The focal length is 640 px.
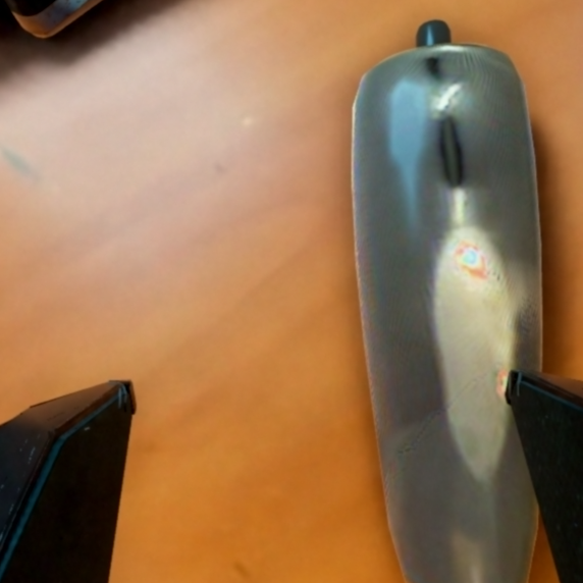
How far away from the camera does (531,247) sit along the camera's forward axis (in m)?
0.12

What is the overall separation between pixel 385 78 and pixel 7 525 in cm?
11.0

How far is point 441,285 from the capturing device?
0.402 ft

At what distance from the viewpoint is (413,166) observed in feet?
0.42

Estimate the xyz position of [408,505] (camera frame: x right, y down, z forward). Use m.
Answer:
(0.023, 0.041, 0.120)

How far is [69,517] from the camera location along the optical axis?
69 mm

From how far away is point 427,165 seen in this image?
0.13m

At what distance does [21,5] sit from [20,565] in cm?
13.2

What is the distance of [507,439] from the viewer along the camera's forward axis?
0.384 ft

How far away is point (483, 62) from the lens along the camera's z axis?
13.1 cm

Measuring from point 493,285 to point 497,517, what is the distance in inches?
1.71

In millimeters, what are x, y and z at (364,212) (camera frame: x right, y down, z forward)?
(15, -15, 133)

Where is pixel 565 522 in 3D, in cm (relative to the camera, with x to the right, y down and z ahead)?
(3.6, 3.0, 8.0)

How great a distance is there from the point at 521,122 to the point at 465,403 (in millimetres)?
57

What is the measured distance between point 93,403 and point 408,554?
2.79 inches

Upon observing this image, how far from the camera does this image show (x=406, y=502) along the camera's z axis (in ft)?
0.39

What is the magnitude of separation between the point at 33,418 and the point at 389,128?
89mm

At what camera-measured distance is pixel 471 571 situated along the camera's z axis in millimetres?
114
